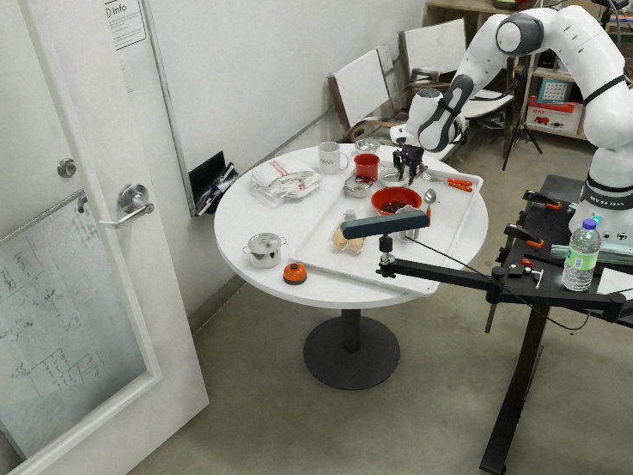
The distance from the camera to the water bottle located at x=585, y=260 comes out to 1.36 m.
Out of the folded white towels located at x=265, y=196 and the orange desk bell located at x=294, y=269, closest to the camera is the orange desk bell.
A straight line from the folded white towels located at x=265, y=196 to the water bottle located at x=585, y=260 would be 1.06 m long.
